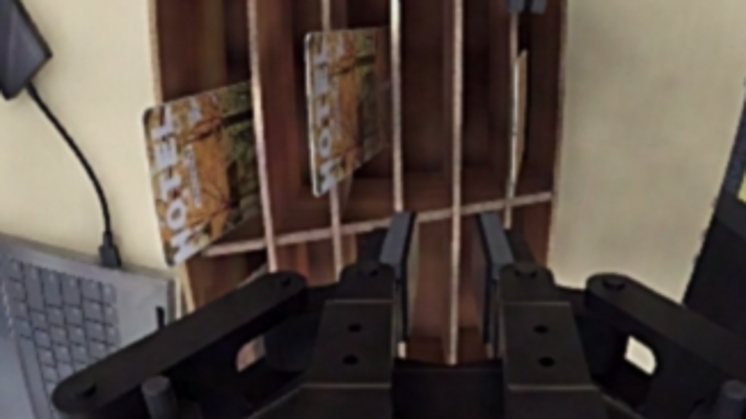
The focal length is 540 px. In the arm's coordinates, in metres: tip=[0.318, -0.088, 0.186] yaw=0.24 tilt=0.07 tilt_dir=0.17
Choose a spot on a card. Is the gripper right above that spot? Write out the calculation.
Card: at (348, 108)
Going straight down, the gripper lands at: (425, 149)
Gap right in the picture ≈ -0.031 m
Gap up in the picture ≈ 0.031 m
Picture right, in the arm's axes = (cos(yaw), sin(yaw)) = (cos(0.24), sin(0.24)) = (0.971, 0.238)
Picture up, in the arm's axes = (-sin(yaw), cos(yaw)) = (-0.238, 0.971)
Move = gap right · picture right + gap up · picture up = -0.031 · (0.971, 0.238) + 0.031 · (-0.238, 0.971) = (-0.037, 0.023) m
New position = tip + move = (0.318, -0.088) + (-0.037, 0.023) = (0.281, -0.065) m
Length of the move = √((-0.037)² + 0.023²) = 0.044 m
Lined up (within 0.02 m)? 0.044 ≥ 0.02, so no
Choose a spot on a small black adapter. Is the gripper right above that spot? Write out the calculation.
Small black adapter: at (5, 24)
Going straight down, the gripper lands at: (425, 149)
Gap right in the picture ≈ -0.268 m
Gap up in the picture ≈ 0.086 m
Picture right, in the arm's axes = (cos(yaw), sin(yaw)) = (cos(0.24), sin(0.24)) = (0.971, 0.238)
Picture up, in the arm's axes = (-sin(yaw), cos(yaw)) = (-0.238, 0.971)
Move = gap right · picture right + gap up · picture up = -0.268 · (0.971, 0.238) + 0.086 · (-0.238, 0.971) = (-0.281, 0.020) m
New position = tip + move = (0.318, -0.088) + (-0.281, 0.020) = (0.037, -0.068) m
Length of the move = √((-0.281)² + 0.020²) = 0.282 m
Lined up (within 0.02 m)? 0.282 ≥ 0.02, so no
